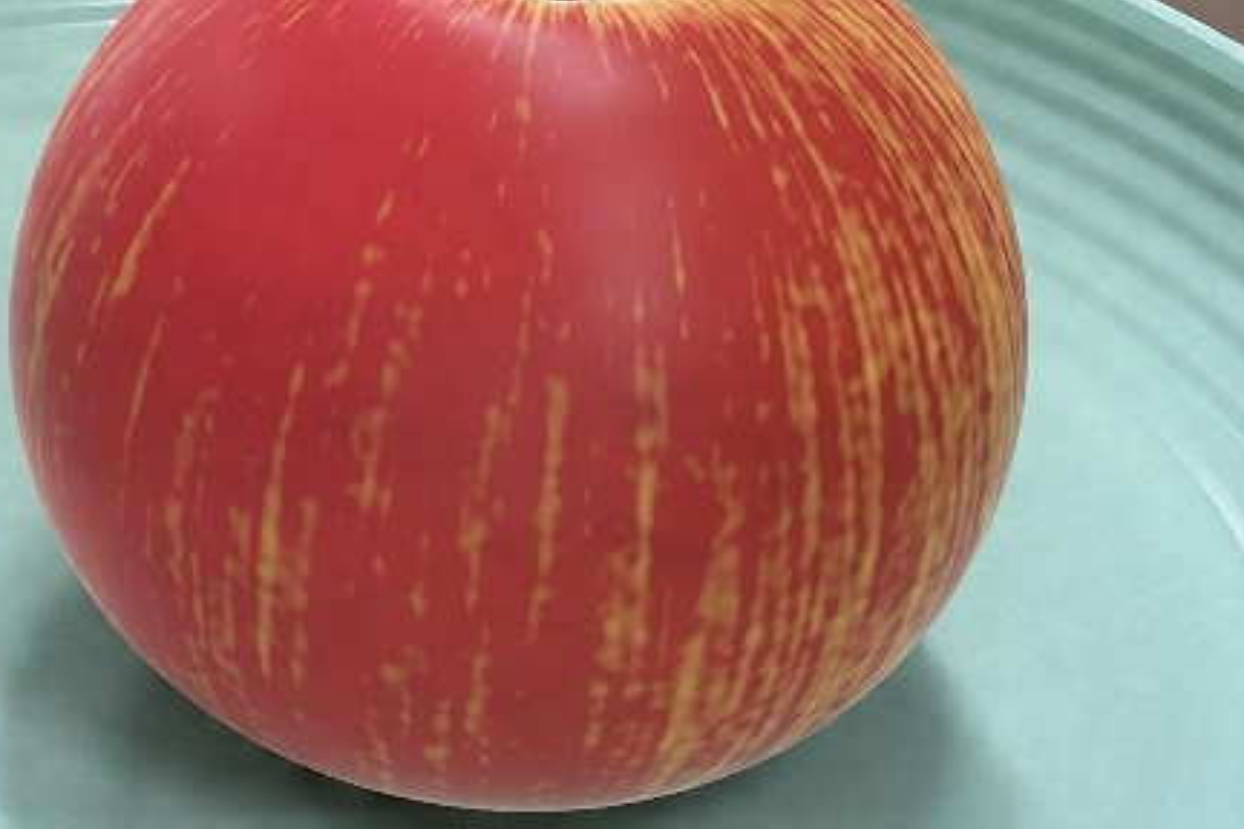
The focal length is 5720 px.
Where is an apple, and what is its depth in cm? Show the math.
Pixel: (678, 188)
Edge pixels: (8, 319), (1027, 319)
Size in the image = 1027 - 8 = 1019 px
True size: about 7.2 cm
Depth = focal length * true size / size in the image = 5720 * 7.2 / 1019 = 40.4 cm
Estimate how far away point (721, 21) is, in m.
0.393
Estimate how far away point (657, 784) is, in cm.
40.4
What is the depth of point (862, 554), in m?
0.394
